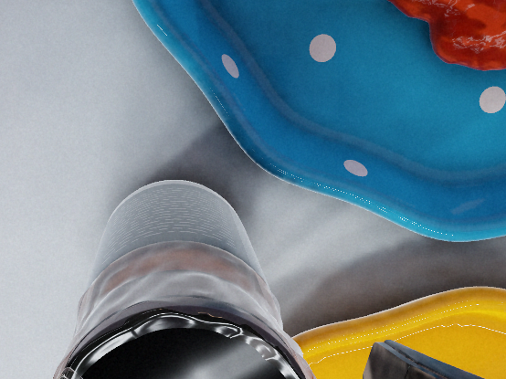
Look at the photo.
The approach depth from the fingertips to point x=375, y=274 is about 67 millimetres.
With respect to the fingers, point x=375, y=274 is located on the right.
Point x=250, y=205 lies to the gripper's right.
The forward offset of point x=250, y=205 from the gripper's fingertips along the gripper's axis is 76 millimetres.
